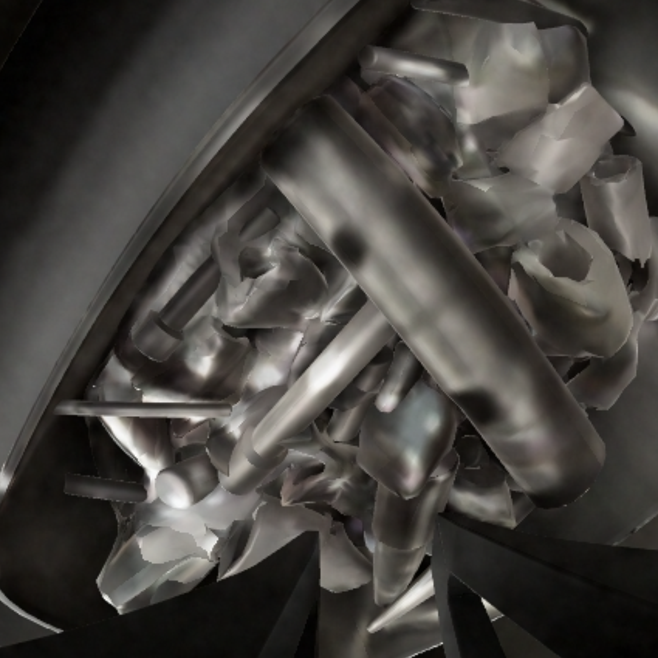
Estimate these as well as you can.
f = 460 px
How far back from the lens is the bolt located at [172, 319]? 82 millimetres
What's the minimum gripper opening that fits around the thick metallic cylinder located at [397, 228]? 16 millimetres
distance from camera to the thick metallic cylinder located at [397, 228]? 62 millimetres
